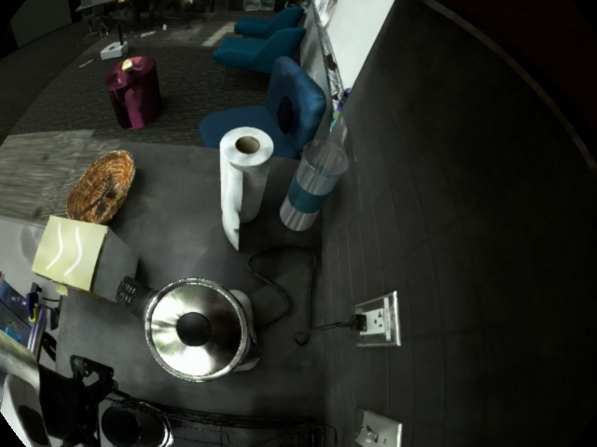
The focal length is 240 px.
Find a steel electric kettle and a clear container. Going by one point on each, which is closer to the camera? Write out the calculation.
Steel electric kettle: pixel (201, 331), depth: about 22.1 cm
Clear container: pixel (318, 177), depth: about 40.2 cm
Compare the depths: 22.1 < 40.2
Closer: steel electric kettle
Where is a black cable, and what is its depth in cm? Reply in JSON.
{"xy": [283, 315], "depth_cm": 47.4}
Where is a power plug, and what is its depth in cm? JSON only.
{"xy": [358, 323], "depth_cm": 30.3}
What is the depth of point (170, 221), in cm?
50.8
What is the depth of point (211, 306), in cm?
23.8
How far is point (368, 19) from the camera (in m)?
0.711
